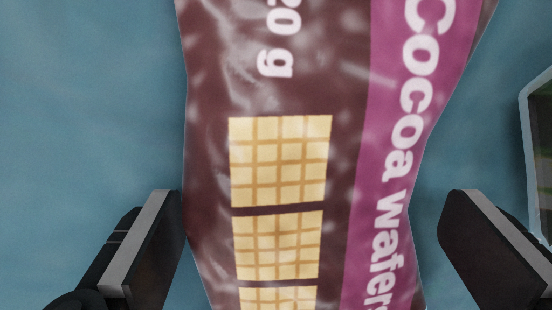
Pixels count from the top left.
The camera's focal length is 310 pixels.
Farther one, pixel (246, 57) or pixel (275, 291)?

pixel (275, 291)

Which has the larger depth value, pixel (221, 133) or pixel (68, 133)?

pixel (68, 133)

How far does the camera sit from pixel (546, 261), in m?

about 0.070 m

